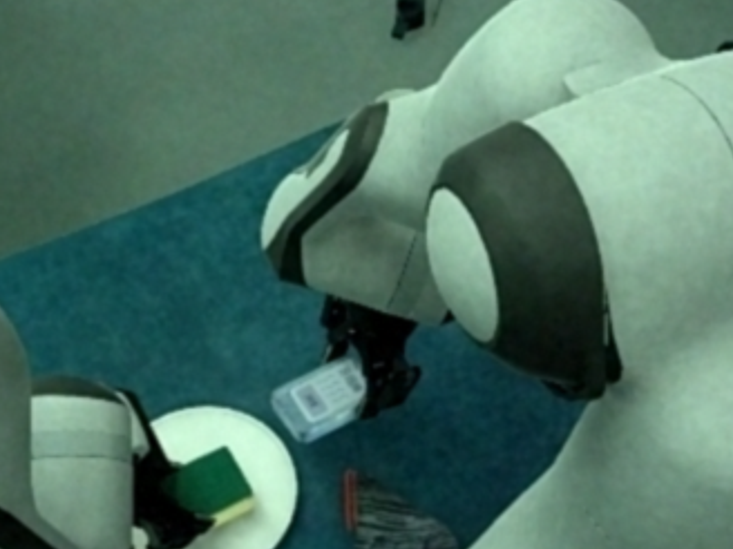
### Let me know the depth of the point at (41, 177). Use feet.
7.7 feet

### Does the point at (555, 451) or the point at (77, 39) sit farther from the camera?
The point at (77, 39)

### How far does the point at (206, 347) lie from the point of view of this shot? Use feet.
4.0 feet

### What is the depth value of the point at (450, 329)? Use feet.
4.0 feet

